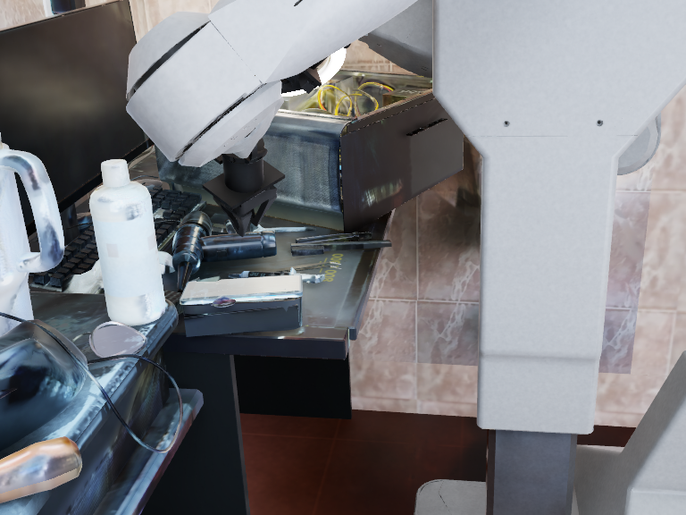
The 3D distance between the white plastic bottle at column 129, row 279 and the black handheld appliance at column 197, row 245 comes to 0.319 m.
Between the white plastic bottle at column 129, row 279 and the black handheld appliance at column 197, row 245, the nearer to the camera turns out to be the white plastic bottle.
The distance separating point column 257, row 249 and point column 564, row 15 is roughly 0.599 m.
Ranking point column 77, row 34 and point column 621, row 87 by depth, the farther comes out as point column 77, row 34.
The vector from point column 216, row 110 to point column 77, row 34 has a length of 0.818 m.
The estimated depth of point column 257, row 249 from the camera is 1.280 m.
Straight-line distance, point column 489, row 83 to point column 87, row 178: 0.718 m.
